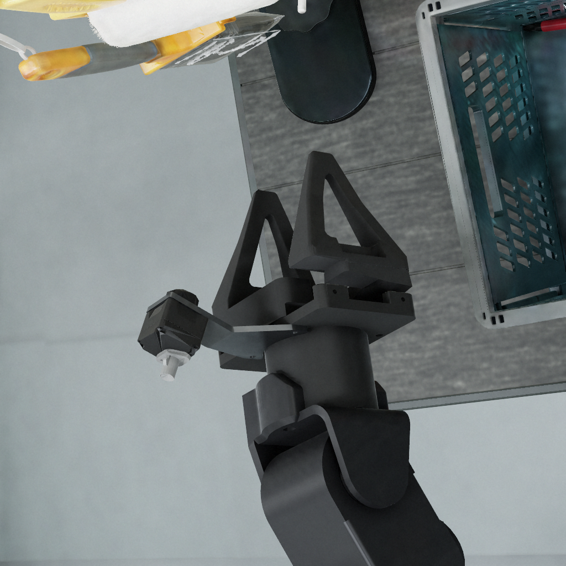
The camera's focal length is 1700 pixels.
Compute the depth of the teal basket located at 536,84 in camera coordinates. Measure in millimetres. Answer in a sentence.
I'd say 1149mm.

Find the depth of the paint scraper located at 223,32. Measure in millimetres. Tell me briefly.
About 1022mm from the camera.

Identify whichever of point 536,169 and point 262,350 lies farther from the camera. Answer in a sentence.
That's point 536,169.

